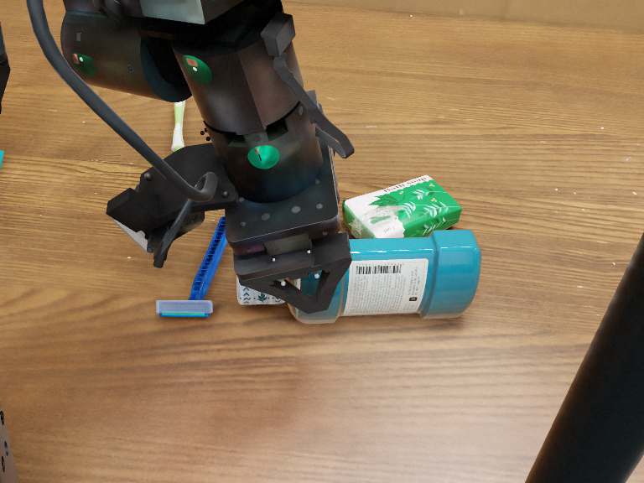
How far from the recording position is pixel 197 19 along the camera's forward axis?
30.6 cm

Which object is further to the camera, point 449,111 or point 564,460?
point 449,111

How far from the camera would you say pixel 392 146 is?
712 mm

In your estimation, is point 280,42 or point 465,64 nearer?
point 280,42

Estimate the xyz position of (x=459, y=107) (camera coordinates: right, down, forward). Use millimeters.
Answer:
(150, -145, 774)

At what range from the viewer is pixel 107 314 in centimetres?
53.0

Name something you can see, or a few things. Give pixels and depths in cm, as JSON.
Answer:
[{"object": "blue razor", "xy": [201, 279], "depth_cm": 55.1}]

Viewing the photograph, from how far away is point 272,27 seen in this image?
0.33 meters

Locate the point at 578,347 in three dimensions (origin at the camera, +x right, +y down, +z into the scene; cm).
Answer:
(19.3, 8.0, 53.8)

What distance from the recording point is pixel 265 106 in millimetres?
355

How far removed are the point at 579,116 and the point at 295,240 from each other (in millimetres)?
497

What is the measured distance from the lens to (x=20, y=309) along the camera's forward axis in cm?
52.8

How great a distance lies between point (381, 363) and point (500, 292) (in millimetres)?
126

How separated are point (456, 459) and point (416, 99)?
0.44 metres

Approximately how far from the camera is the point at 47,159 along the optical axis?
25.96 inches

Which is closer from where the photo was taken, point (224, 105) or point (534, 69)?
point (224, 105)

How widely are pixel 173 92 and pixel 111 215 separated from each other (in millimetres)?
83

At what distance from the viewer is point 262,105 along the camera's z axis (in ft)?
1.16
